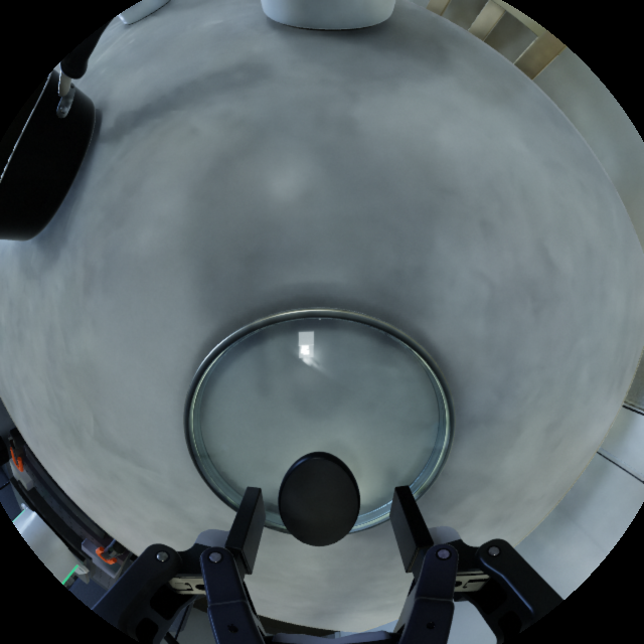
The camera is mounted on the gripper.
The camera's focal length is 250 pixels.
* **claw alignment to the glass lid located at 303,420:** Left: 1.1 cm and up: 3.9 cm
* **pixel 526,190 L/R of the jaws:** Right
* **gripper tip distance to the black pot located at 72,177:** 29.8 cm
